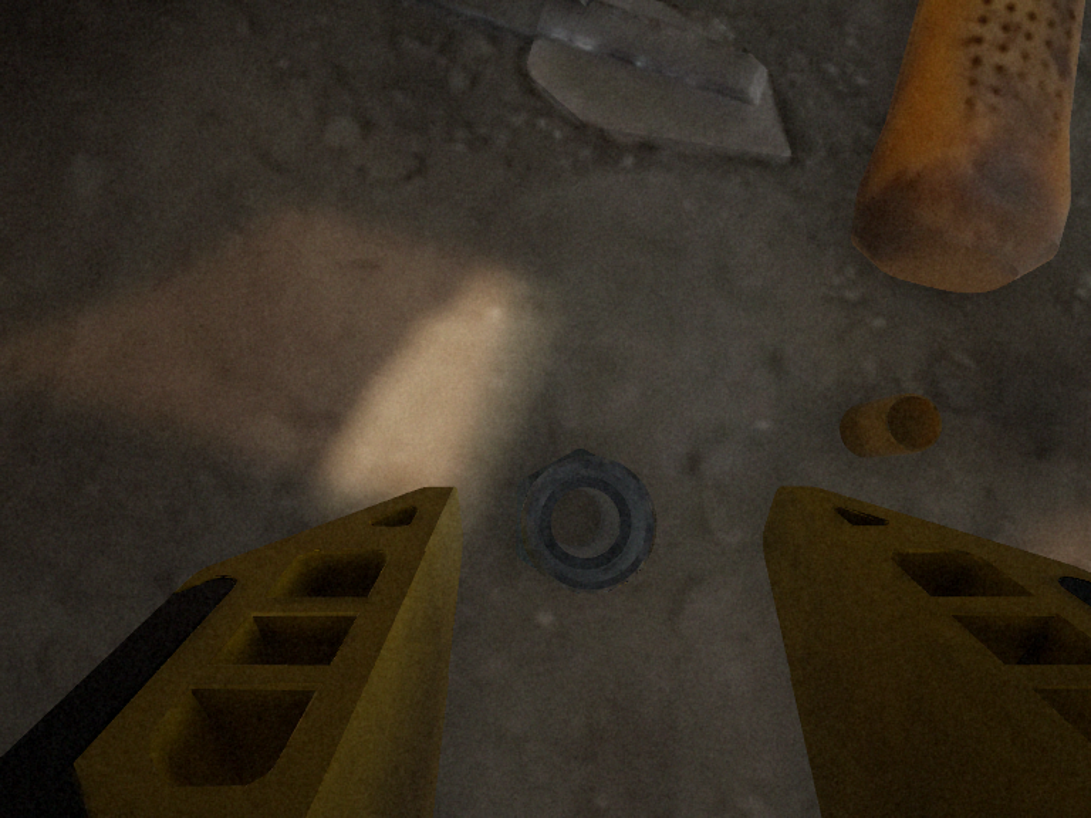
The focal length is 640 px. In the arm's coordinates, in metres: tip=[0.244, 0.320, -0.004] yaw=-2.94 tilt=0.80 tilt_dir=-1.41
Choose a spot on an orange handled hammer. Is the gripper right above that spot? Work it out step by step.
Orange handled hammer: at (931, 191)
Going straight down, the gripper lands at: (593, 507)
Error right in the image ~ 0.059 m
Error up in the image ~ 0.057 m
Image right, in the arm's axes = (cos(yaw), sin(yaw)) = (cos(-2.94), sin(-2.94)) = (-0.980, -0.200)
Image up, in the arm's axes = (-sin(yaw), cos(yaw)) = (0.200, -0.980)
Move = error right * image right + error up * image up = 0.059 * (-0.980, -0.200) + 0.057 * (0.200, -0.980) = (-0.046, -0.068) m
Target = tip + move = (0.244, 0.320) + (-0.046, -0.068) = (0.198, 0.252) m
Distance to move = sqrt((-0.046)**2 + (-0.068)**2) = 0.082 m
Lined up (within 0.02 m)? 0.082 >= 0.02, so no
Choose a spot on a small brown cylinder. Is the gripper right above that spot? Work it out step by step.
Small brown cylinder: at (924, 428)
Going straight down, the gripper lands at: (593, 507)
Error right in the image ~ 0.063 m
Error up in the image ~ 0.016 m
Image right, in the arm's axes = (cos(yaw), sin(yaw)) = (cos(-2.94), sin(-2.94)) = (-0.980, -0.200)
Image up, in the arm's axes = (-sin(yaw), cos(yaw)) = (0.200, -0.980)
Move = error right * image right + error up * image up = 0.063 * (-0.980, -0.200) + 0.016 * (0.200, -0.980) = (-0.059, -0.028) m
Target = tip + move = (0.244, 0.320) + (-0.059, -0.028) = (0.185, 0.292) m
Distance to move = sqrt((-0.059)**2 + (-0.028)**2) = 0.065 m
Lined up (within 0.02 m)? 0.065 >= 0.02, so no
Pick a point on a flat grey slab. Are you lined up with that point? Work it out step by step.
Flat grey slab: at (584, 63)
Going straight down, the gripper lands at: (593, 507)
Error right in the image ~ -0.001 m
Error up in the image ~ 0.098 m
Image right, in the arm's axes = (cos(yaw), sin(yaw)) = (cos(-2.94), sin(-2.94)) = (-0.980, -0.200)
Image up, in the arm's axes = (-sin(yaw), cos(yaw)) = (0.200, -0.980)
Move = error right * image right + error up * image up = -0.001 * (-0.980, -0.200) + 0.098 * (0.200, -0.980) = (0.021, -0.096) m
Target = tip + move = (0.244, 0.320) + (0.021, -0.096) = (0.265, 0.224) m
Distance to move = sqrt(0.021**2 + (-0.096)**2) = 0.098 m
Lined up (within 0.02 m)? 0.098 >= 0.02, so no
